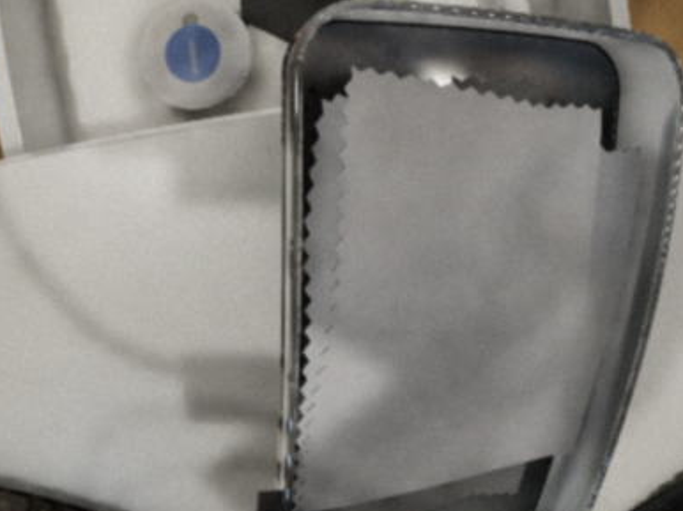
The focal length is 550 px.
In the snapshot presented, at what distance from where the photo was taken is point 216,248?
0.535ft

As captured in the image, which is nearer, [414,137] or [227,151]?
[414,137]

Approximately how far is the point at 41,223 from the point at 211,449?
0.098 meters

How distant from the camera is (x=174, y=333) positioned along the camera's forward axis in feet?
0.557

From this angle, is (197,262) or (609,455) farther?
(197,262)

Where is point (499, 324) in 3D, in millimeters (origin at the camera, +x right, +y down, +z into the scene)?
(33, 14, 110)

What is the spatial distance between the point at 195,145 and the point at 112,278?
5.0 centimetres

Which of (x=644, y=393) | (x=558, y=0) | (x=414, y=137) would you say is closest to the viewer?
(x=414, y=137)

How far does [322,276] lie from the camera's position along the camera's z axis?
0.333ft

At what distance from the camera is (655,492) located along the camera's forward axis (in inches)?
8.95

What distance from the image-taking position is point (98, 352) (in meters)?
0.169

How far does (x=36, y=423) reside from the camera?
0.175 metres

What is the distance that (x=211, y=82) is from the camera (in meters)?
0.262

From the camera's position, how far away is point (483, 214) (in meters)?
0.103

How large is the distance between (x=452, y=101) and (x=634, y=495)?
226 mm

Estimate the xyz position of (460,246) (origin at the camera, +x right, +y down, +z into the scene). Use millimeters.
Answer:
(22, -2, 102)

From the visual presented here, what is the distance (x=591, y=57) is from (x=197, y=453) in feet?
0.573
